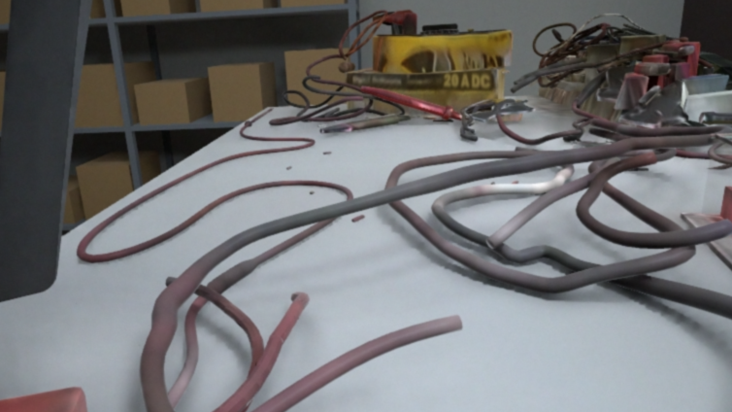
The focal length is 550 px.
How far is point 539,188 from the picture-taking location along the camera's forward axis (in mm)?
282

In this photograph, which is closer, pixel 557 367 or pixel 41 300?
pixel 557 367

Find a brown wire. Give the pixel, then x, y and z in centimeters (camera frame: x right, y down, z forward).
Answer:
[630, 238], at (8.1, 1.0, 17.4)

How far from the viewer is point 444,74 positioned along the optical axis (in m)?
0.550

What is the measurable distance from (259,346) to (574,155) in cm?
13.3

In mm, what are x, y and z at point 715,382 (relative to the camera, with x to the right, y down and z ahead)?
(81, 41, 132)

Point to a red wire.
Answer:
(129, 251)

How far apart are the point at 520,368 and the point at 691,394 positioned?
36 mm

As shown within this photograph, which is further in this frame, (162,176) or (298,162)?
(298,162)

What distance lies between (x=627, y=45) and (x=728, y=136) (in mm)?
265

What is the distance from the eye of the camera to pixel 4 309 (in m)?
0.177

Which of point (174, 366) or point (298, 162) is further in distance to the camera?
point (298, 162)

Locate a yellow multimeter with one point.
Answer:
(431,48)

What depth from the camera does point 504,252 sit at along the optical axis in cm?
20.2

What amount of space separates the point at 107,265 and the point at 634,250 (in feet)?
0.662

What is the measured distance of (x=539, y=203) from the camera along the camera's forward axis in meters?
0.212

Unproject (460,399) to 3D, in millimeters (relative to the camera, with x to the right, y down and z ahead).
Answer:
(21, 44, 127)

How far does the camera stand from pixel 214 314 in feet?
0.557

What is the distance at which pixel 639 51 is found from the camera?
0.454 metres

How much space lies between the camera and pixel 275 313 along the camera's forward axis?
0.169 meters
